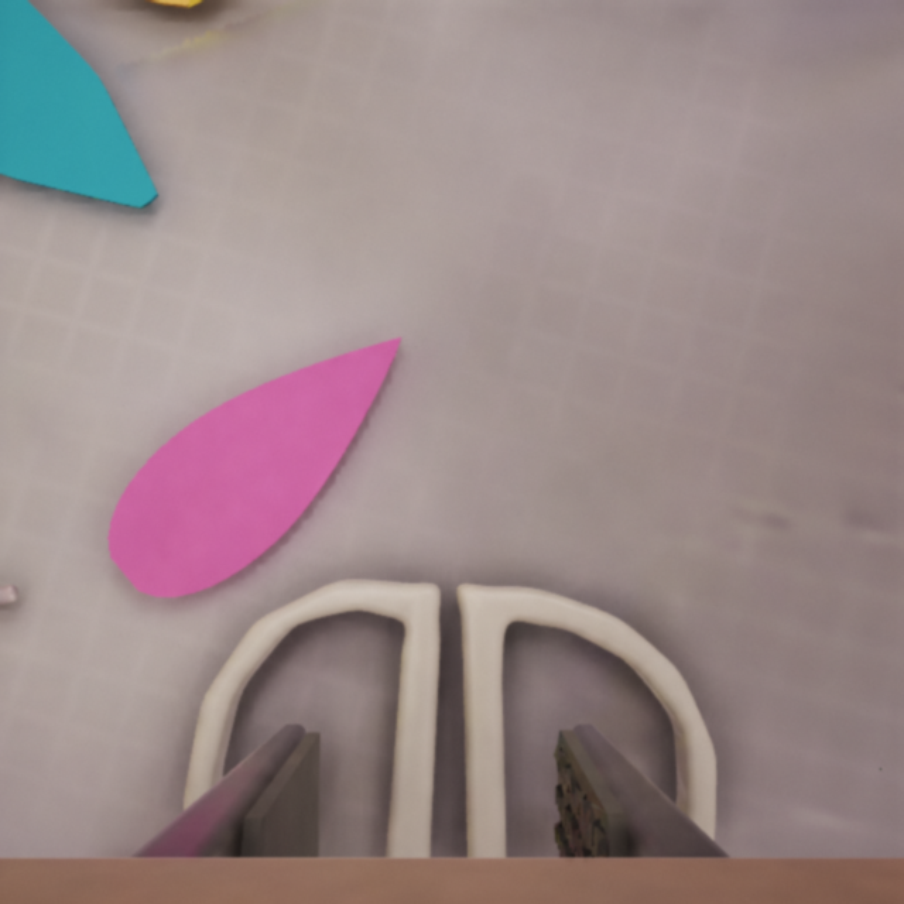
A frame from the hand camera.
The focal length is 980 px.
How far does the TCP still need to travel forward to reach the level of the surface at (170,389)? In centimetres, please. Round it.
Around 2 centimetres
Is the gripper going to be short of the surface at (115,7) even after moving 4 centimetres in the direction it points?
No
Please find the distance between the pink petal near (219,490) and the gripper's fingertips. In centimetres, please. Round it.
Around 7 centimetres
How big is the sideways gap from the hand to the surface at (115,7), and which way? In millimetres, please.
62 millimetres left
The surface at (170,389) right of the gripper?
No
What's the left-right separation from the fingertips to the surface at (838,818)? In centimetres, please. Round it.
7 centimetres right
